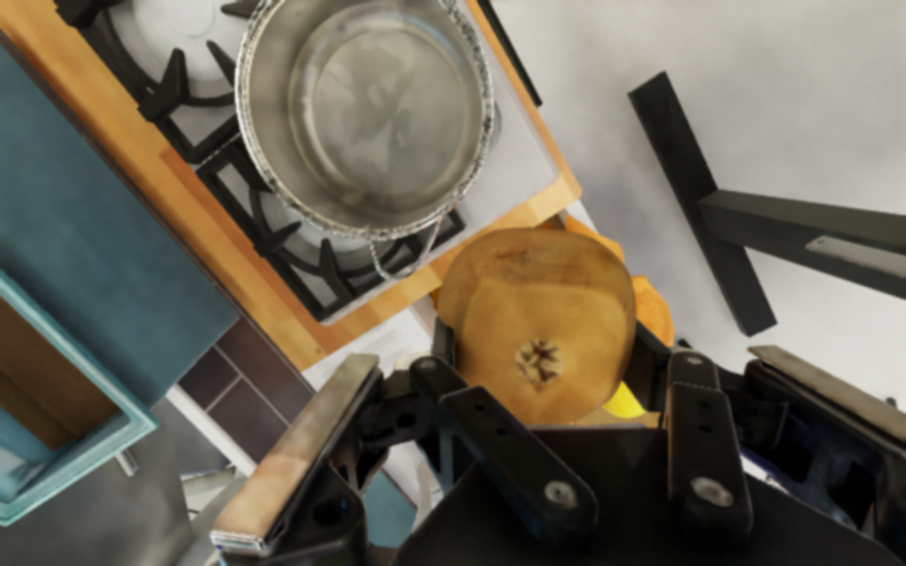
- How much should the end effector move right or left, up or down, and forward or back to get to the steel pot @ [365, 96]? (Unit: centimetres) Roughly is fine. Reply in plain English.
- Relative to the jaws and in their own frame, the steel pot @ [365, 96] is 9 centimetres to the left, 10 centimetres up and 12 centimetres forward.
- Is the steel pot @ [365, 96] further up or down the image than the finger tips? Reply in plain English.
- In the image, the steel pot @ [365, 96] appears further up.
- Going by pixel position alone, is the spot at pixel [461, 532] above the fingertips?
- No.
